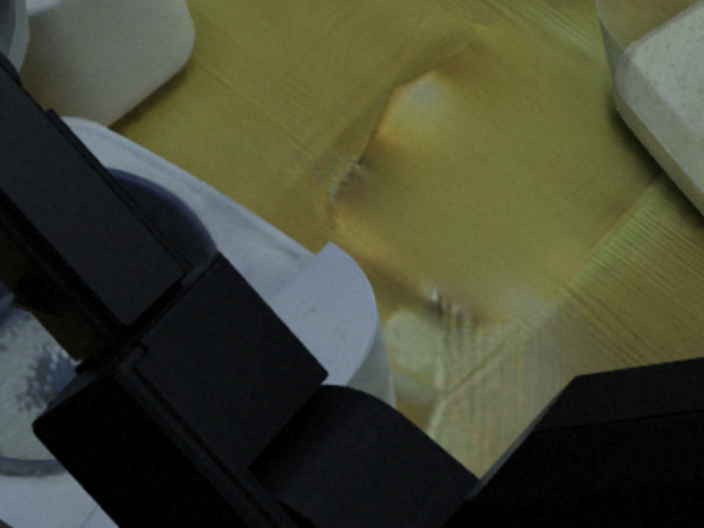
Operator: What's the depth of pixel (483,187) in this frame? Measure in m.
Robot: Around 2.16 m
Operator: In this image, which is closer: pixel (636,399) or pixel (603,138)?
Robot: Pixel (636,399)
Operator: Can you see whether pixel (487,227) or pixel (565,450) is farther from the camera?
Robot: Pixel (487,227)
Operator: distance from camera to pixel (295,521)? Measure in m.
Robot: Around 1.57 m
